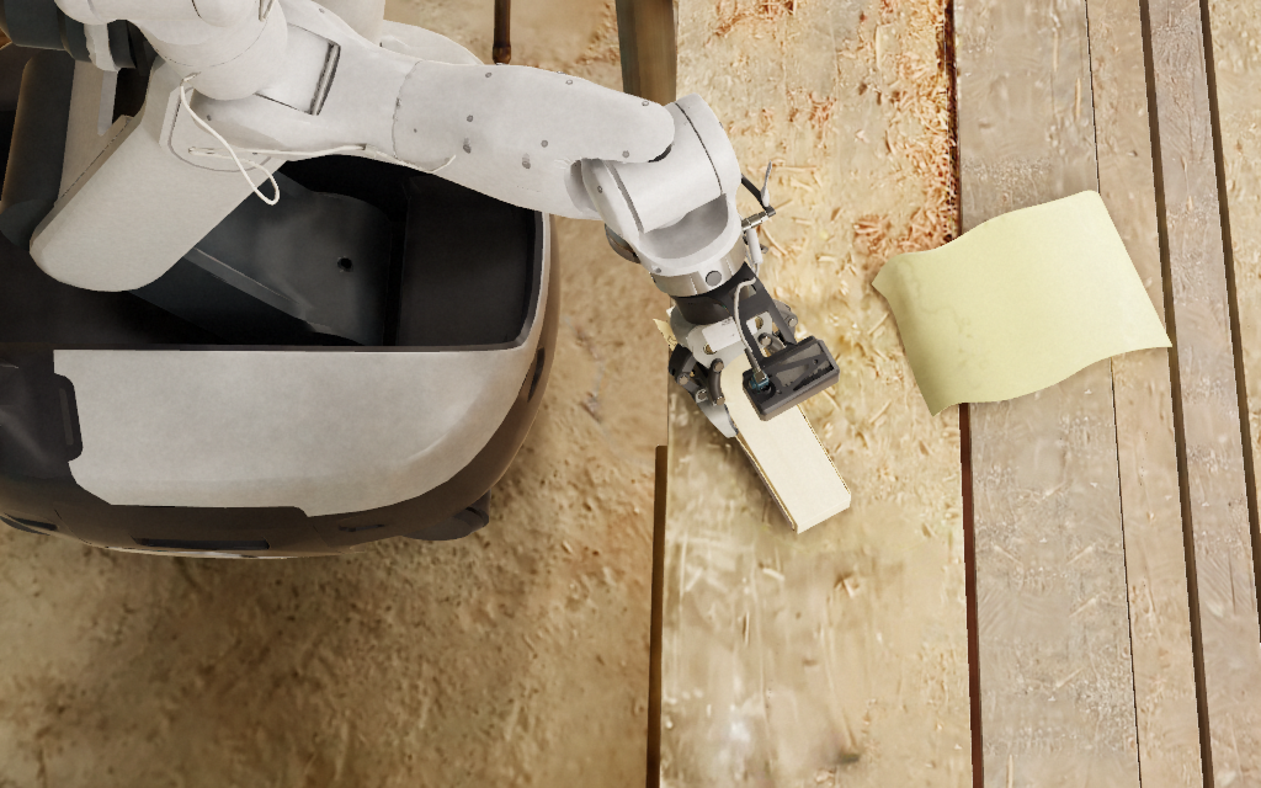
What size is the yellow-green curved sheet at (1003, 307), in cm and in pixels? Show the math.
Physical size ≈ 20.3 cm
Edge pixels: (902, 340), (1132, 265)
Apparent size = √((1132 - 902)² + (340 - 265)²) = 242 px
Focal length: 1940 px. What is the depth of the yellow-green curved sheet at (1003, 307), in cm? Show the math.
Distance from the camera = focal length · physical size / apparent size = 1940 · 20.3 / 242 = 162.7 cm
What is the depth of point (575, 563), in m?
2.335
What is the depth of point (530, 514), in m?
2.363
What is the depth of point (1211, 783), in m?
1.472
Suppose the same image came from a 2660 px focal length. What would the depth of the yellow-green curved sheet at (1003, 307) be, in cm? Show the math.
Distance from the camera = focal length · physical size / apparent size = 2660 · 20.3 / 242 = 223.1 cm
